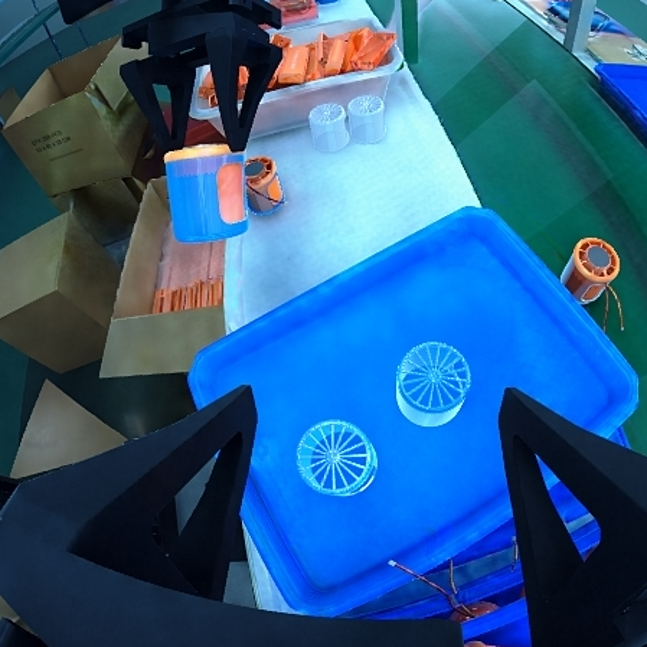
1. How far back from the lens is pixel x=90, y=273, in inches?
About 47.8 in from the camera.
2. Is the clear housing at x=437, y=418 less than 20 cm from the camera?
no
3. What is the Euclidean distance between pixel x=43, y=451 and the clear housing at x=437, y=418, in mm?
Close to 1588 mm.
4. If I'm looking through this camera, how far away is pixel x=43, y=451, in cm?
About 124.4 cm.
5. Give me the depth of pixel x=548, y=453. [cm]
About 7.6 cm.
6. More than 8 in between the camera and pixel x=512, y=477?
no
